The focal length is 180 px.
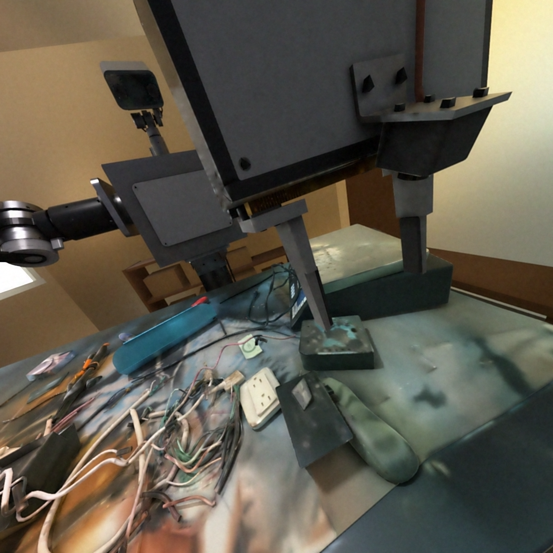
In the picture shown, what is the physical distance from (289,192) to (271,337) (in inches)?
10.19

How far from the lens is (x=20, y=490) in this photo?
0.664ft

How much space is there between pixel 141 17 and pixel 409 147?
11.3 centimetres

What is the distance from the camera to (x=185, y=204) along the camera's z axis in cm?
52.4

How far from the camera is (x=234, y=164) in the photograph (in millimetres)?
63

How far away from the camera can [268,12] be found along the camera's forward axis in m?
0.056

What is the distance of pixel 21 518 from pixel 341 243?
655 mm

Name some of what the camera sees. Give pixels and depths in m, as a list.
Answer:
- white electrical outlet (259, 392): 0.266 m
- dark grey box (355, 348): 0.266 m

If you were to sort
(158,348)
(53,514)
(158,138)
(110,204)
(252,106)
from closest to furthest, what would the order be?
1. (252,106)
2. (53,514)
3. (158,348)
4. (110,204)
5. (158,138)

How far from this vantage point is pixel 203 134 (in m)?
0.058

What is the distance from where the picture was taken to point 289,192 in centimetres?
9.1

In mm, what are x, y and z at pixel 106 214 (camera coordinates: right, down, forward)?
(-467, -171, 485)

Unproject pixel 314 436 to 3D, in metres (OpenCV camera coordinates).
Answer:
(0.038, 0.163, 0.179)

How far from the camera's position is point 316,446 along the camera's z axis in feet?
0.565

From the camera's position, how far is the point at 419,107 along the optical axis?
6.3cm

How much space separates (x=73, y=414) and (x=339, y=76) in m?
0.604

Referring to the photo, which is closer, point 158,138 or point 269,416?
point 269,416
